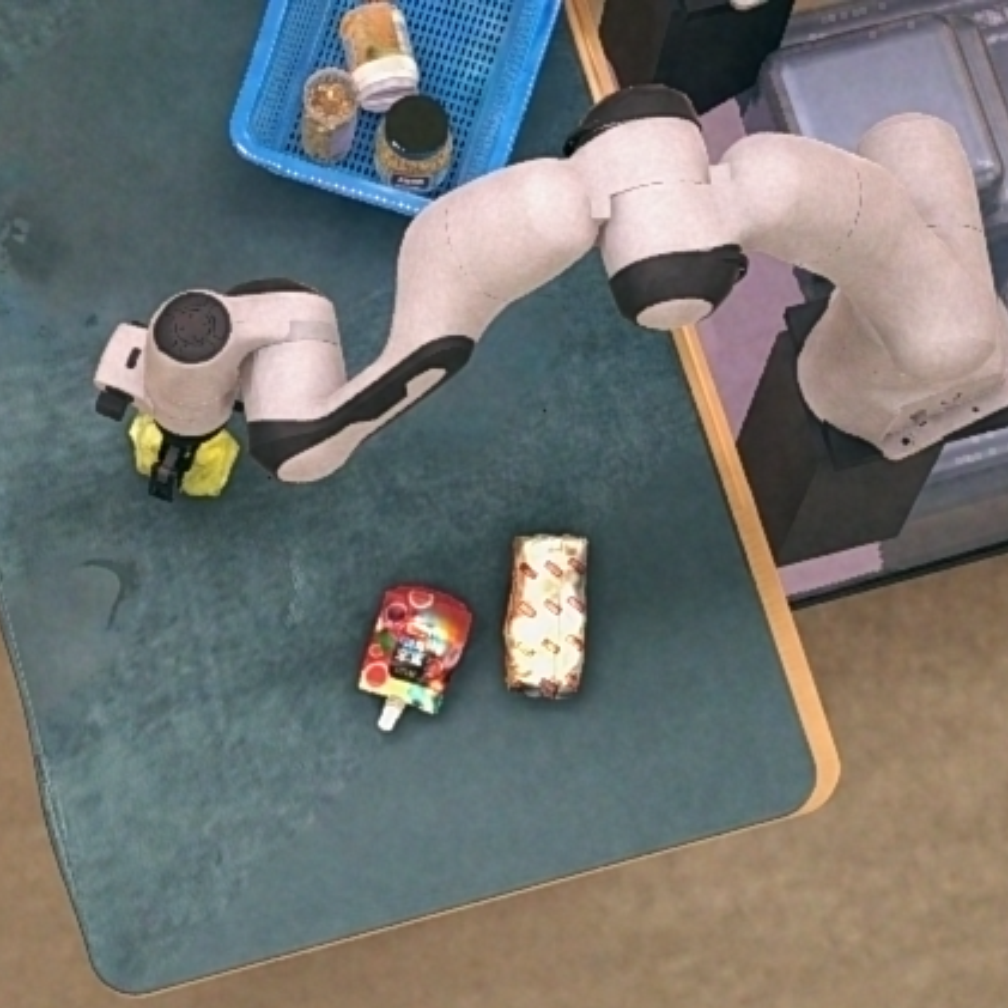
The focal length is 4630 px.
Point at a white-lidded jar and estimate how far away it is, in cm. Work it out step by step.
Position in the image: (360, 27)
Edge pixels: (342, 42), (406, 27)
Apparent size = √((406 - 342)² + (42 - 27)²) = 66 px
Physical size ≈ 6.6 cm
Depth = focal length · physical size / apparent size = 4630 · 6.6 / 66 = 463.0 cm
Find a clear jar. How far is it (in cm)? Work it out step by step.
Position in the image: (326, 137)
Edge pixels: (302, 134), (351, 139)
Apparent size = √((351 - 302)² + (139 - 134)²) = 49 px
Physical size ≈ 5.0 cm
Depth = focal length · physical size / apparent size = 4630 · 5.0 / 49 = 472.4 cm
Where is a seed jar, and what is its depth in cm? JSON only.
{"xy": [417, 175], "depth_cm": 456.2}
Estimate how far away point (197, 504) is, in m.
4.51
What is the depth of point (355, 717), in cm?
445.5
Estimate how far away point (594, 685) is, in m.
4.48
